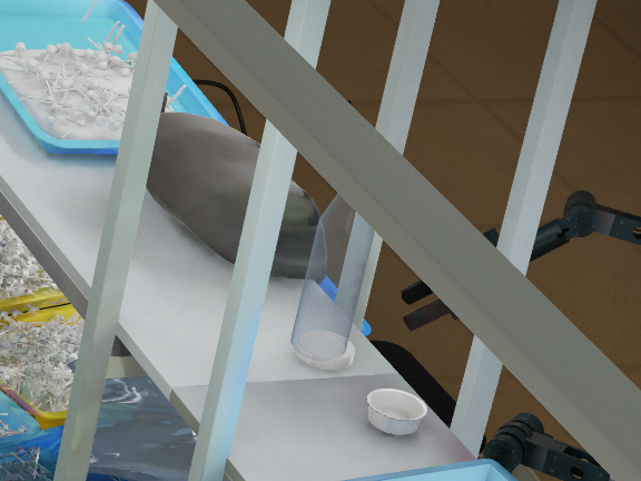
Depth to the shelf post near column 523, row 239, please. around 3.68 m
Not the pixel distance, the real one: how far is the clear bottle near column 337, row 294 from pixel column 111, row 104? around 0.62 m
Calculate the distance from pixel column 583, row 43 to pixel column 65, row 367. around 1.23 m
